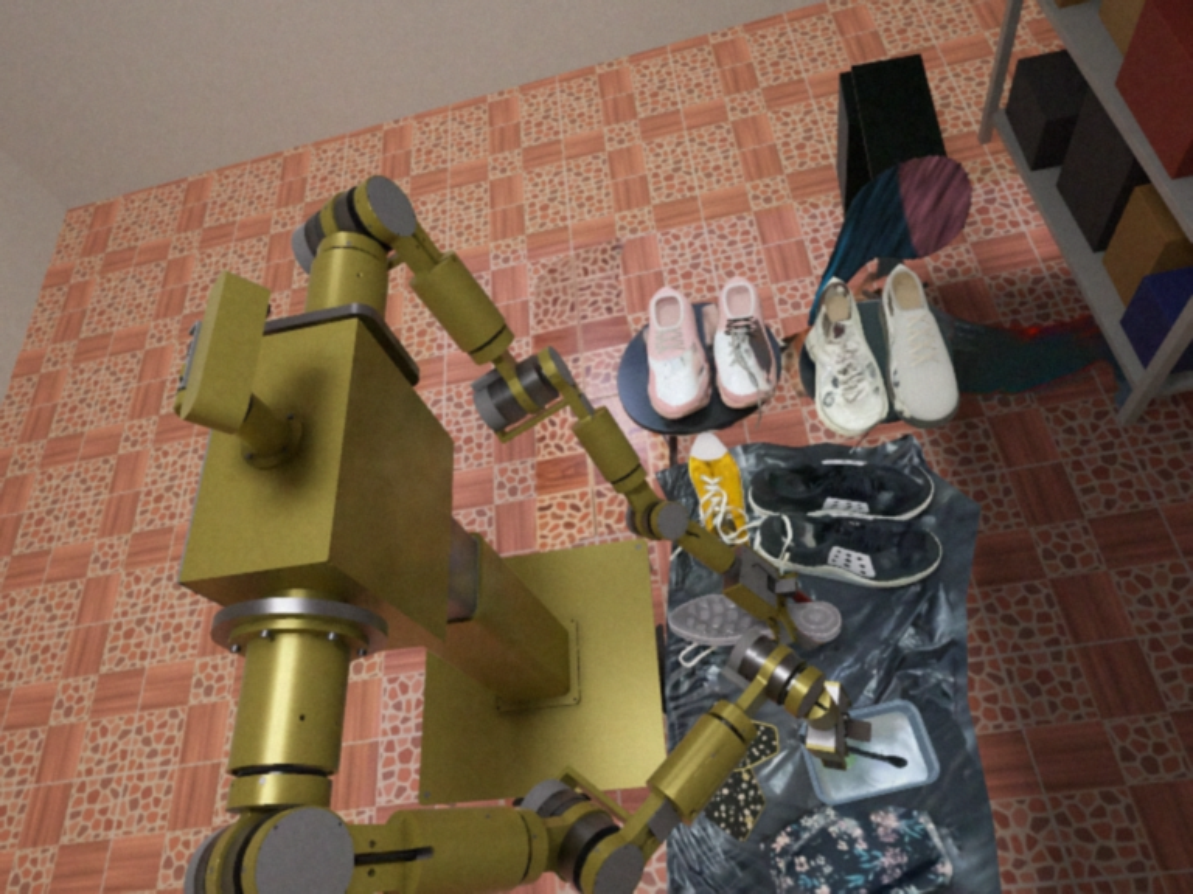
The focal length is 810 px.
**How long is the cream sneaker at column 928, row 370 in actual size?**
Tip to tip, the cream sneaker at column 928, row 370 measures about 32 cm.

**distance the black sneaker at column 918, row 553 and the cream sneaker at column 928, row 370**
Between the black sneaker at column 918, row 553 and the cream sneaker at column 928, row 370, the distance is 34 cm.

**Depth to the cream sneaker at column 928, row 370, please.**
The cream sneaker at column 928, row 370 appears at a camera distance of 151 cm.

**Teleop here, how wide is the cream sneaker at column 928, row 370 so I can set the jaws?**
The estimated width of the cream sneaker at column 928, row 370 is 10 cm.

